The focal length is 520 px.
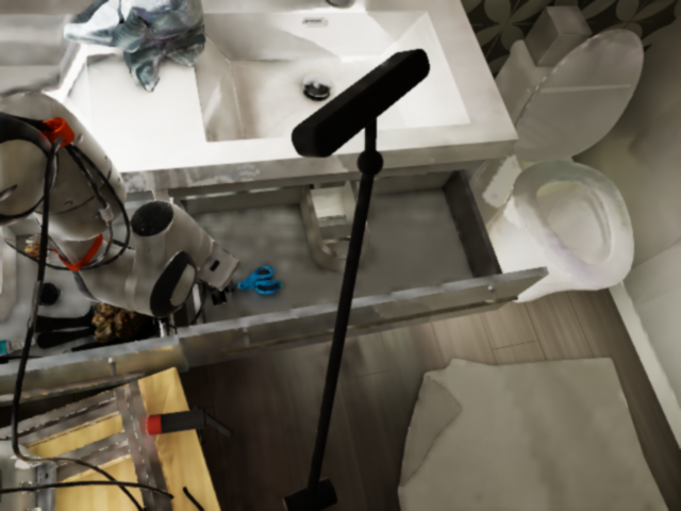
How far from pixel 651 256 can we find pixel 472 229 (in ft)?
3.30

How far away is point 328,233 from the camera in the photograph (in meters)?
1.35

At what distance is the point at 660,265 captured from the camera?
6.057ft

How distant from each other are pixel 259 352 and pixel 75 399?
0.78m

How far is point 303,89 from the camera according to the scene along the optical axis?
4.049 ft

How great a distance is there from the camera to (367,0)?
121.2 cm

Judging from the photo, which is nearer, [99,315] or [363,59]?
[99,315]

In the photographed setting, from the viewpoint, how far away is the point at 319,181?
45.28 inches

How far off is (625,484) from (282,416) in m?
1.18

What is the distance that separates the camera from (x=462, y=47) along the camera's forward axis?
1.21 metres

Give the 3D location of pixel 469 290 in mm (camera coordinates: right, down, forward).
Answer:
(261, 70, 1052)

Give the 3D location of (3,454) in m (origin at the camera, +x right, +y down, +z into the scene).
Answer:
(-0.479, 0.282, 0.740)

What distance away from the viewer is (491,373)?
182.7cm

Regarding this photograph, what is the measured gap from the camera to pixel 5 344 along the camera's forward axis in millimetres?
980

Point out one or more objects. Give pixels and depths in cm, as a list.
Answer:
- crumpled cloth [163, 34]: 97.3 cm
- blue scissors [252, 284]: 114.0 cm

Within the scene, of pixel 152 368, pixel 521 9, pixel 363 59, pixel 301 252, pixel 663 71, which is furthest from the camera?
pixel 663 71

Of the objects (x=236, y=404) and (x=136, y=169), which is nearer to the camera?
(x=136, y=169)

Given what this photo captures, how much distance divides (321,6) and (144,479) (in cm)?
101.7
